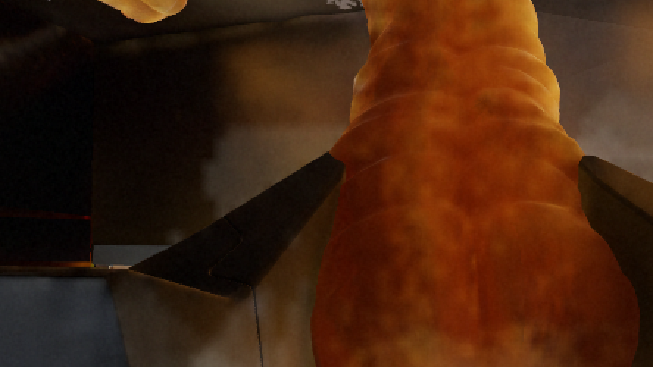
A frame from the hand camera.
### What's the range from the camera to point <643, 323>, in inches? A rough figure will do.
3 inches.

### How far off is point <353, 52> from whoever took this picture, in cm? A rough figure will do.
Roughly 32 centimeters from the viewpoint.

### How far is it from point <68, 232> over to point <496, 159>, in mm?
316 millimeters

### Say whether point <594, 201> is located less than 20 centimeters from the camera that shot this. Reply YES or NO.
YES.

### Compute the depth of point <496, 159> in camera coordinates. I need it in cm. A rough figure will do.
About 9 centimeters.

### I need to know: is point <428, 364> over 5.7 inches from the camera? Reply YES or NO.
NO.

